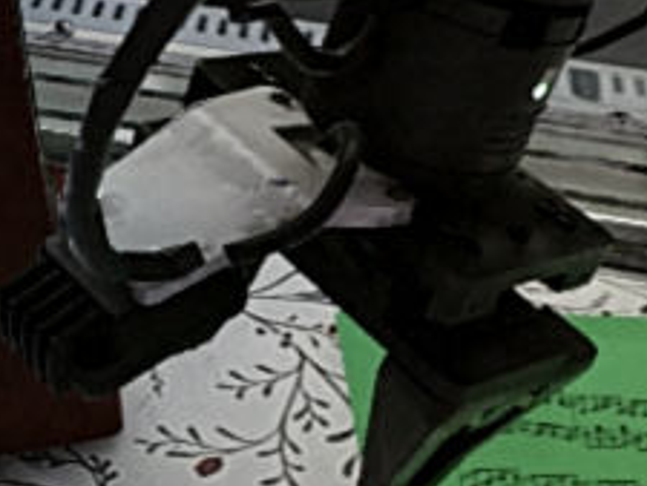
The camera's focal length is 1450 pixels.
* **pixel 168,84 depth value:** 0.707 meters
* **pixel 10,309 or pixel 182,455 nearer camera:** pixel 10,309
* **real distance pixel 130,234 to pixel 265,268:** 0.284 meters
* **point-to-point distance pixel 90,67–pixel 165,234:** 0.401 meters
* **camera depth of pixel 165,234:** 0.326 meters
* **est. distance pixel 10,309 to pixel 182,455:** 0.207 meters
